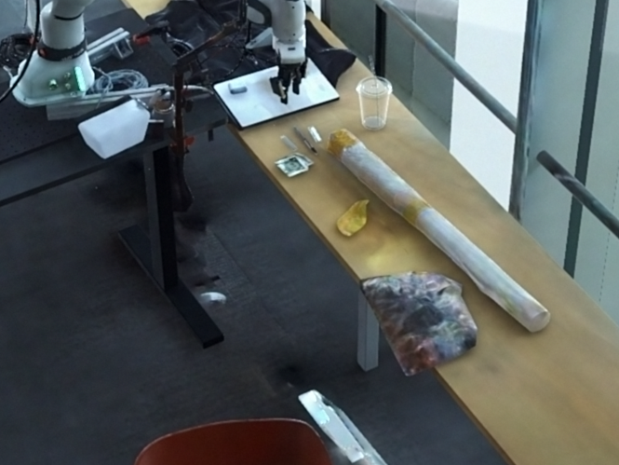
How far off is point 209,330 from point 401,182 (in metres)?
0.955

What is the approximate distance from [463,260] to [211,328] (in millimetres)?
1131

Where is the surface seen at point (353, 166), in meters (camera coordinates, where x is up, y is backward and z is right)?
(0.174, -4.601, 0.115)

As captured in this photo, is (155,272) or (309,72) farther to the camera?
(155,272)

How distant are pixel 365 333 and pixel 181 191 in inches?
28.11

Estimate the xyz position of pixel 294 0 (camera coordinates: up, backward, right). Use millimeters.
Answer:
(602, -4527, -38)

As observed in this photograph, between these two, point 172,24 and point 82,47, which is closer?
point 82,47

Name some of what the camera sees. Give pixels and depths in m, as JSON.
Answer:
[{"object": "long roll", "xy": [384, 175], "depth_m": 4.544}]

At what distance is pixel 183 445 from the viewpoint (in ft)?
13.210

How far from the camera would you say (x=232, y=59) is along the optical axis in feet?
16.413

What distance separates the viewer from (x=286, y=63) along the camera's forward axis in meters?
4.655

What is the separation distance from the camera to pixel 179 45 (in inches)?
196.36

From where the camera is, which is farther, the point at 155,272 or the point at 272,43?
the point at 155,272

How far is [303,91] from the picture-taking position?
4.881m

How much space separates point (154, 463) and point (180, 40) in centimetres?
153.5

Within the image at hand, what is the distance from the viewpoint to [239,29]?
4.437 meters

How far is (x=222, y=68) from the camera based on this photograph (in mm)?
4954

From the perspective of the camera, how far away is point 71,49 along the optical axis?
4.550 meters
